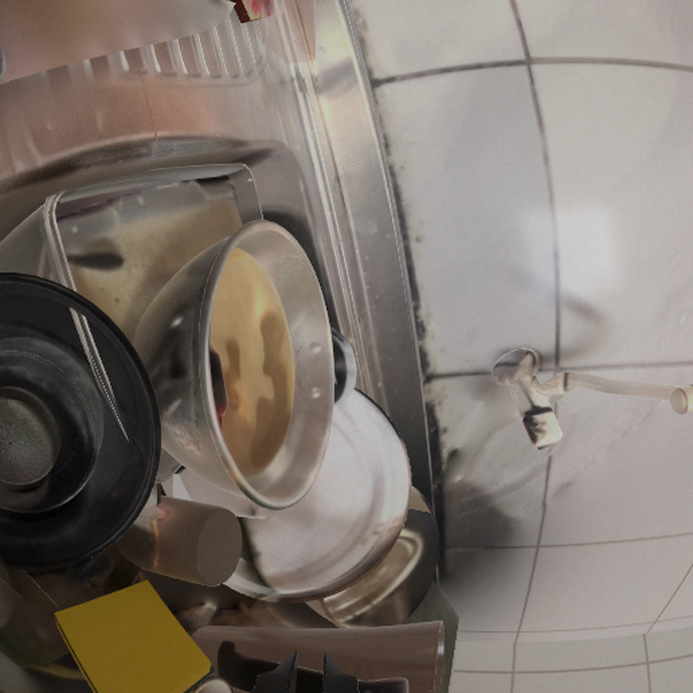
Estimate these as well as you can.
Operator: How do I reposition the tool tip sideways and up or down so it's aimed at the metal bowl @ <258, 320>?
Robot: Left by 1.4 inches, then up by 7.1 inches.
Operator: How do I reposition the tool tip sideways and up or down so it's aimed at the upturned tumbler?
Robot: Left by 2.9 inches, then up by 1.5 inches.
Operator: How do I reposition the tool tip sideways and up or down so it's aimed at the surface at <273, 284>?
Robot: Left by 1.2 inches, then up by 8.4 inches.
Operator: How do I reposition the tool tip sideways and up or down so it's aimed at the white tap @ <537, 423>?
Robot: Right by 9.1 inches, then up by 4.6 inches.
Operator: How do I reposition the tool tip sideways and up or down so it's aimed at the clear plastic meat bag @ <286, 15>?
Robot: Left by 1.0 inches, then up by 16.8 inches.
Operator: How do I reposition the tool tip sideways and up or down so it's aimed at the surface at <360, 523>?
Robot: Right by 1.4 inches, then up by 1.2 inches.
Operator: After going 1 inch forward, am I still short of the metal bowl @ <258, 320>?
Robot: Yes.
